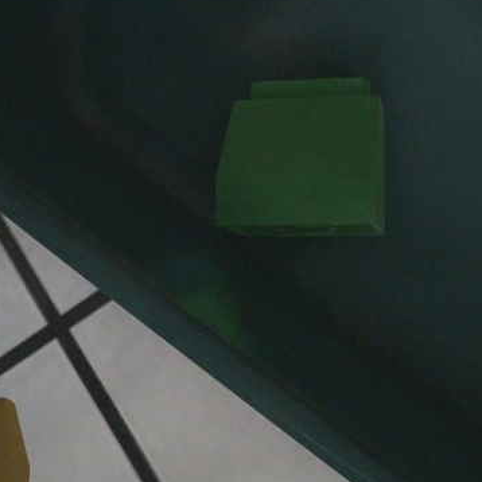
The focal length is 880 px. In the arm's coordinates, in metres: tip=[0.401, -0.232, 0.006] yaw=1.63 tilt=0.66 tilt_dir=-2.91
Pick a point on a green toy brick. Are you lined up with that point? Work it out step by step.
Green toy brick: pixel (286, 154)
Going straight down, the gripper lands at: (367, 371)
Offset right in the image ≈ -0.015 m
Offset up in the image ≈ 0.044 m
Image right, in the arm's axes = (cos(yaw), sin(yaw)) = (cos(1.63), sin(1.63)) = (-0.059, 0.998)
Image up, in the arm's axes = (-sin(yaw), cos(yaw)) = (-0.998, -0.059)
Move = offset right * image right + offset up * image up = -0.015 * (-0.059, 0.998) + 0.044 * (-0.998, -0.059) = (-0.043, -0.018) m
Goal = tip + move = (0.401, -0.232) + (-0.043, -0.018) = (0.358, -0.250) m
Length of the move = sqrt((-0.043)^2 + (-0.018)^2) = 0.047 m
Lined up (within 0.02 m)? 0.047 >= 0.02, so no
